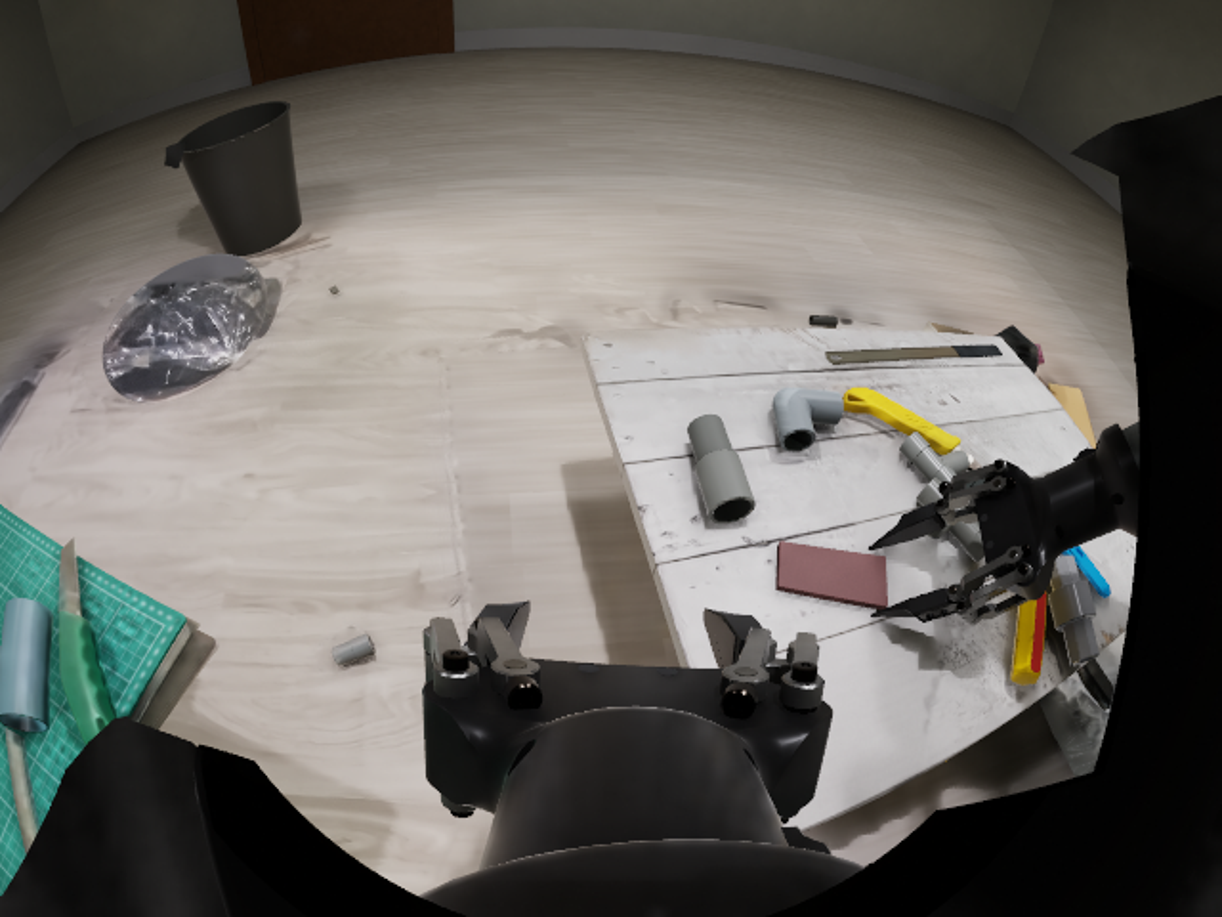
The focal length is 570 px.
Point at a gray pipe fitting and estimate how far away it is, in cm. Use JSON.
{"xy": [709, 436], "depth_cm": 40.7}
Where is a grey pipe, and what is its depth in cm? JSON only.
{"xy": [18, 637], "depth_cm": 22.8}
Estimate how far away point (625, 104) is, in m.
1.570
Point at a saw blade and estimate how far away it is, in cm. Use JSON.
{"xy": [959, 352], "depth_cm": 54.8}
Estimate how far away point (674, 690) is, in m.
0.125
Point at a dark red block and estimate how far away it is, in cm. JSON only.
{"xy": [858, 575], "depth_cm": 36.9}
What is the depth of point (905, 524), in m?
0.360
